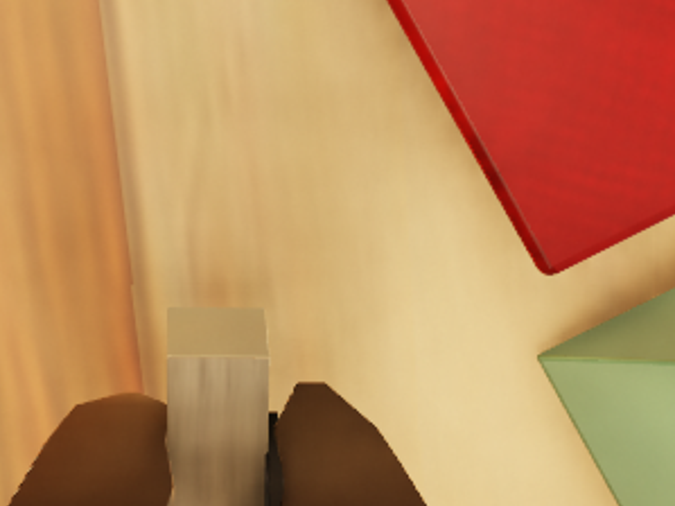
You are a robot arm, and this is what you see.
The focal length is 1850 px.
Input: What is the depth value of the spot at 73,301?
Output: The z-distance from the camera to the spot at 73,301 is 0.218 m.
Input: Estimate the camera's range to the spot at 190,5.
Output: The spot at 190,5 is at a depth of 0.204 m.
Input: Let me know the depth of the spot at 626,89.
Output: Along the camera's viewing axis, the spot at 626,89 is 0.180 m out.
